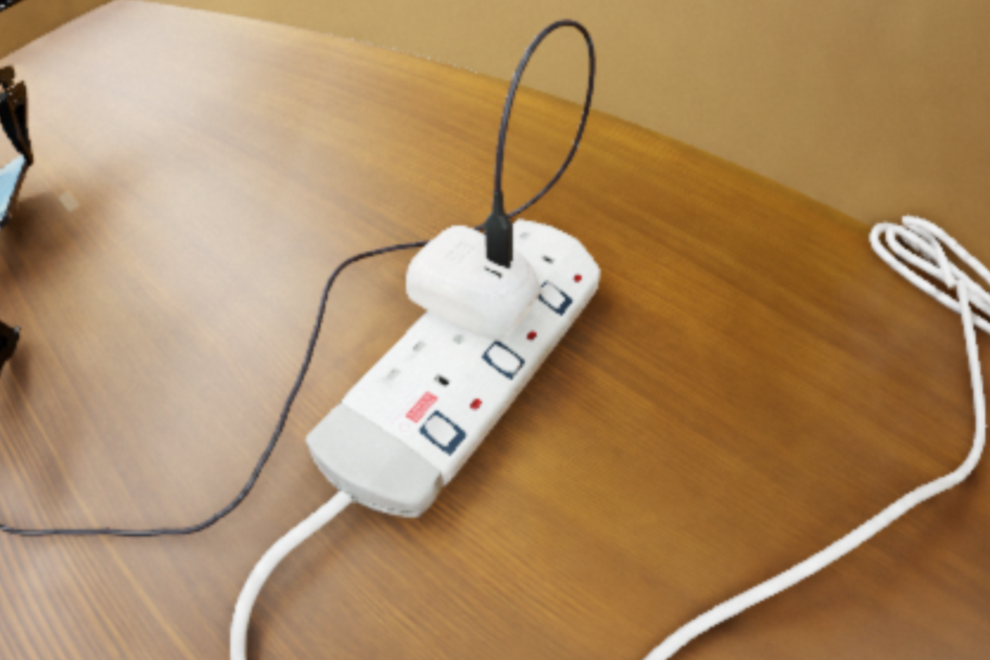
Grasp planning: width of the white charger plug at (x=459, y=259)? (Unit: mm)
41
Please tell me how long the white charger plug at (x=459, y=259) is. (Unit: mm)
68
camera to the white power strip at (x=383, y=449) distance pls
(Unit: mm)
281
